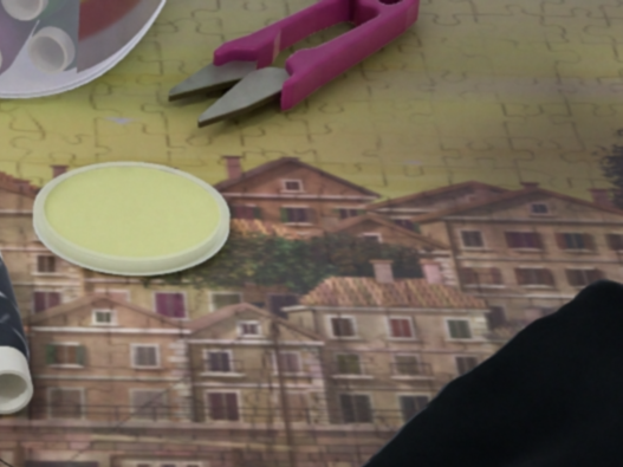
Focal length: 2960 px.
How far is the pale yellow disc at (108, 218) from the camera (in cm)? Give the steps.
Physical size ~ 4.7 cm
Edges: (33, 218), (229, 218)
Apparent size = 229 - 33 = 196 px
Distance = focal length * physical size / apparent size = 2960 * 4.7 / 196 = 71.0 cm
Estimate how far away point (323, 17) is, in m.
0.797
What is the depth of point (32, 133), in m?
0.746
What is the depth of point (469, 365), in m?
0.670
